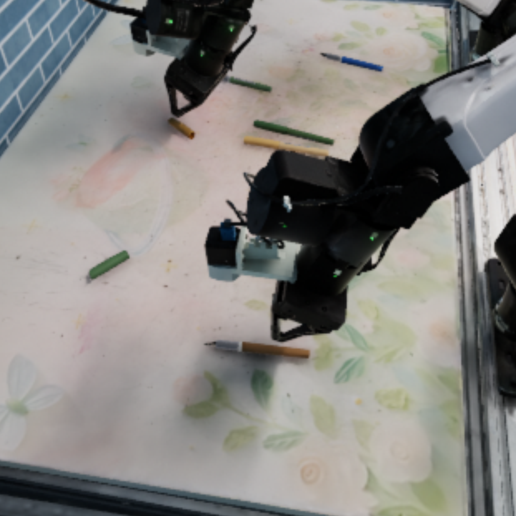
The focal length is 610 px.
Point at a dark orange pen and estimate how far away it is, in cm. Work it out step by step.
Position in the image: (261, 347)
Opposite edges: (209, 343), (310, 354)
Size in the image = √((310 - 209)² + (354 - 343)²) = 102 px
Real size ≈ 11.9 cm
Depth = focal length · real size / size in the image = 610 · 11.9 / 102 = 71.2 cm
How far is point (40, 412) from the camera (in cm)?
66.9
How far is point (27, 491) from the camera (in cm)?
66.4
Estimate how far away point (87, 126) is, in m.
1.021
